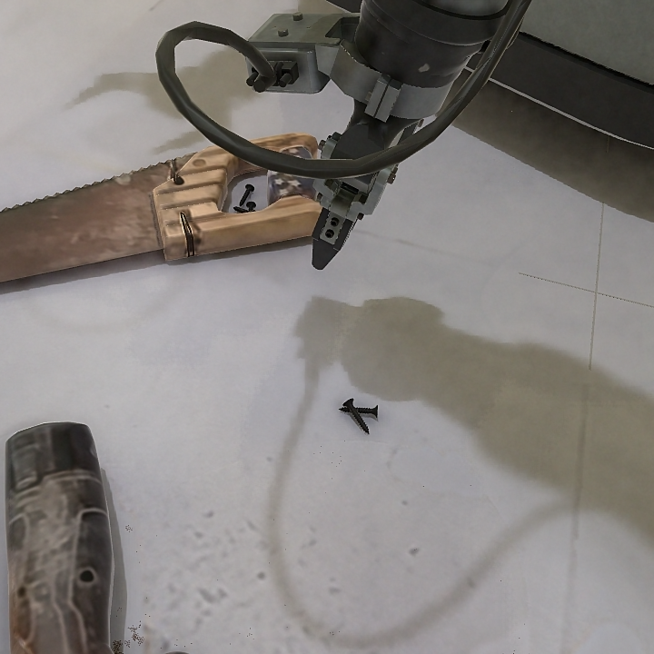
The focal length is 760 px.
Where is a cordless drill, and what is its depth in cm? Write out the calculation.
Pixel: (68, 486)
Opposite edges: (6, 540), (111, 536)
Apparent span = sqrt((111 - 6)^2 + (540 - 536)^2) = 105 px
Actual span ≈ 4.8 cm
Distance from the camera = focal length * actual span / apparent span = 760 * 4.8 / 105 = 34.7 cm
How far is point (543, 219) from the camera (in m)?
0.62
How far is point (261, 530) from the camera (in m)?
0.41
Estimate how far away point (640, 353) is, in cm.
51.6
